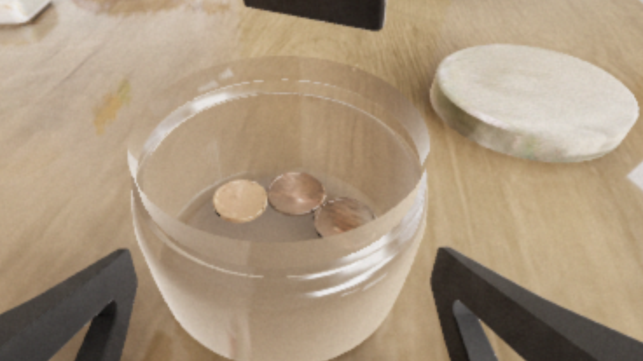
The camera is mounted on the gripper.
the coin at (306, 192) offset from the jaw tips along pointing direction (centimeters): 4.8
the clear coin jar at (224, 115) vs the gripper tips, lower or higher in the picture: higher
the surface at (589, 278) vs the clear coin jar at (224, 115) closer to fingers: clear coin jar at (224, 115)
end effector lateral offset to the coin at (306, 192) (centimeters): 1.0 to the right
